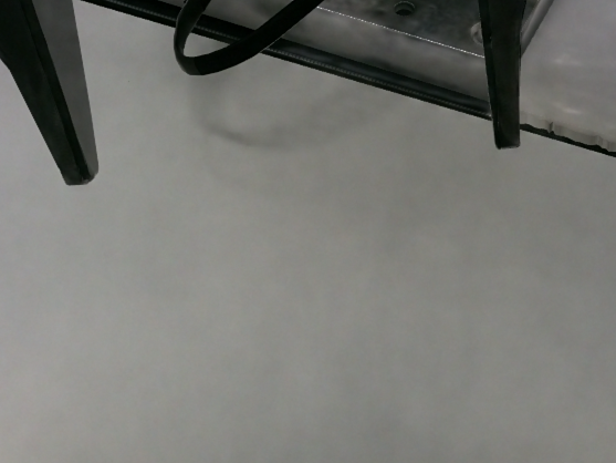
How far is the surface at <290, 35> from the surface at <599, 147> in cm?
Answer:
They're about 11.3 cm apart.
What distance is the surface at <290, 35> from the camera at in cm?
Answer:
The camera is 92.3 cm from the surface at <290, 35>.
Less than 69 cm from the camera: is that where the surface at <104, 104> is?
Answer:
No.
